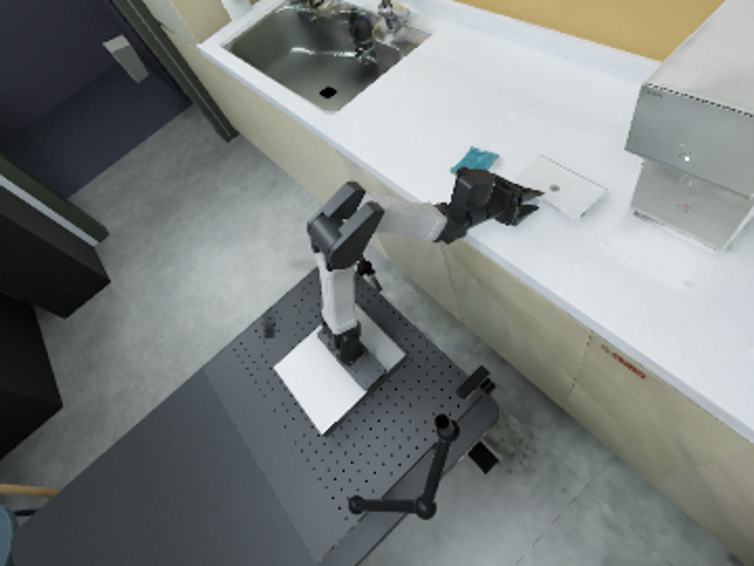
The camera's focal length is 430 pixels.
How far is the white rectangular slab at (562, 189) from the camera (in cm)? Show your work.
Actual size ≈ 18.1 cm
Endpoints: (524, 170), (594, 206)
Apparent size = √((594 - 524)² + (206 - 170)²) = 79 px
Distance from the camera = focal length × actual size / apparent size = 430 × 18.1 / 79 = 98.5 cm
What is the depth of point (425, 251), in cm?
143.1
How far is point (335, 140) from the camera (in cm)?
129.8
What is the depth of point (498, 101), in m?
1.188
